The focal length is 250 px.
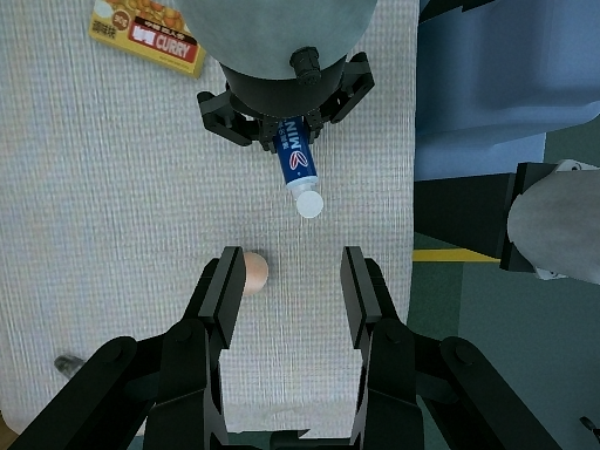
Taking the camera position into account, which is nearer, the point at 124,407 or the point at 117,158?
the point at 124,407

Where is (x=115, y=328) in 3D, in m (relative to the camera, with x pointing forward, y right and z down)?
(0.416, -0.310, 0.174)

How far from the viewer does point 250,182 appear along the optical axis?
15.23 inches

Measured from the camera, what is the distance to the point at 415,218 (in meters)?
0.691

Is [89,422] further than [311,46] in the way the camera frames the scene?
No

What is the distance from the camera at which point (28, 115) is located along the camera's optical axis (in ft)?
1.215

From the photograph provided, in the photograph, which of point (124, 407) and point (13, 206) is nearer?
point (124, 407)

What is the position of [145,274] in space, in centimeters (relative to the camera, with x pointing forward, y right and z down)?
(40.5, -25.2, 8.1)

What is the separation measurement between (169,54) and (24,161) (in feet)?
0.920

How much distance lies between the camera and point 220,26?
8.3 cm

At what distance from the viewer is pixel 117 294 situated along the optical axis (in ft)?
1.341

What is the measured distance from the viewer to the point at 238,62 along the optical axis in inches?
3.90

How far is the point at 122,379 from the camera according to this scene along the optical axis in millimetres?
67

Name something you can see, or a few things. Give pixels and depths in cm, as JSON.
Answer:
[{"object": "toothpaste tube", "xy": [295, 140], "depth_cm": 25.2}]

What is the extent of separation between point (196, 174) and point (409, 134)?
13.20 inches

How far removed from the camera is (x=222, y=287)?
0.299 feet

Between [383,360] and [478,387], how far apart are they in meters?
0.024

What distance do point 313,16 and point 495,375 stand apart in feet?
0.383
